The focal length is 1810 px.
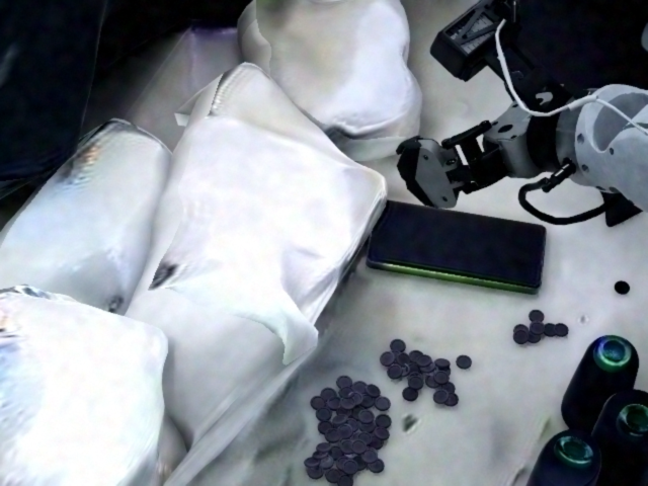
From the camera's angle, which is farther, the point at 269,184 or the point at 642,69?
the point at 642,69

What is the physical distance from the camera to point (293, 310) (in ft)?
5.075

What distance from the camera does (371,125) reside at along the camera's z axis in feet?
5.829

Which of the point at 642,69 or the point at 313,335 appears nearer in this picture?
the point at 313,335

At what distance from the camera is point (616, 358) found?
1.551 m

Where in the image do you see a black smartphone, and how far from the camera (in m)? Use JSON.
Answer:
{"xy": [464, 259], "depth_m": 1.716}

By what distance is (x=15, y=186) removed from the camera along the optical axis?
163.3 centimetres

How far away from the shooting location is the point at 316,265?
1633 mm

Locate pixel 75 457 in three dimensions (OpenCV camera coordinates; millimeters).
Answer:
(-191, 165, 1392)

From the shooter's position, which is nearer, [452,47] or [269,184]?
[452,47]

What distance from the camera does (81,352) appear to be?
1.422 m

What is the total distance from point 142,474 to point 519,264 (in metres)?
0.456

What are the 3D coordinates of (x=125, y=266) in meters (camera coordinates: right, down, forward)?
(-0.180, 0.022, 1.637)

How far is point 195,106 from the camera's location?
1763 mm

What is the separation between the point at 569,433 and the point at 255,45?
1.768 ft

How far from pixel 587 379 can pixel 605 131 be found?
11.67 inches

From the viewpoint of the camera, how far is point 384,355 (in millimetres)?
1653

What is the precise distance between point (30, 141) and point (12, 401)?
340mm
